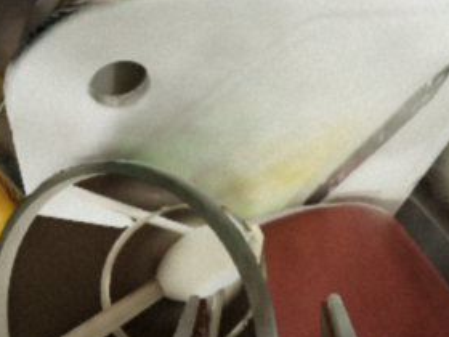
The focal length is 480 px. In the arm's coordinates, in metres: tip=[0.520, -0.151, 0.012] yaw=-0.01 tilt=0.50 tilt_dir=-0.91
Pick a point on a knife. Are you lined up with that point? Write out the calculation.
Knife: at (343, 170)
Going straight down, the gripper lands at: (218, 211)
Gap right in the picture ≈ 0.082 m
Gap up in the picture ≈ -0.019 m, after correcting for the viewing angle (in raw pixels, the point is above the landing spot)
Picture right, in the arm's axes = (cos(yaw), sin(yaw)) = (cos(-0.01), sin(-0.01)) = (1.000, -0.010)
Picture up, in the arm's axes = (-sin(yaw), cos(yaw)) = (0.010, 1.000)
Move = gap right * picture right + gap up * picture up = 0.082 * (1.000, -0.010) + (-0.019) * (0.010, 1.000) = (0.082, -0.020) m
Target = tip + move = (0.520, -0.151) + (0.082, -0.020) = (0.602, -0.171) m
Length of the move = sqrt(0.082^2 + (-0.020)^2) = 0.084 m
Lined up (within 0.02 m)? 0.084 >= 0.02, so no
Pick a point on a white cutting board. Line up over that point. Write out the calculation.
White cutting board: at (321, 52)
Going straight down, the gripper lands at: (218, 211)
Gap right in the picture ≈ 0.047 m
Gap up in the picture ≈ 0.072 m
Picture right, in the arm's axes = (cos(yaw), sin(yaw)) = (cos(-0.01), sin(-0.01)) = (1.000, -0.010)
Picture up, in the arm's axes = (-sin(yaw), cos(yaw)) = (0.010, 1.000)
Move = gap right * picture right + gap up * picture up = 0.047 * (1.000, -0.010) + 0.072 * (0.010, 1.000) = (0.048, 0.072) m
Target = tip + move = (0.520, -0.151) + (0.048, 0.072) = (0.568, -0.079) m
Length of the move = sqrt(0.048^2 + 0.072^2) = 0.087 m
Lined up before moving (within 0.02 m)? 0.087 >= 0.02, so no
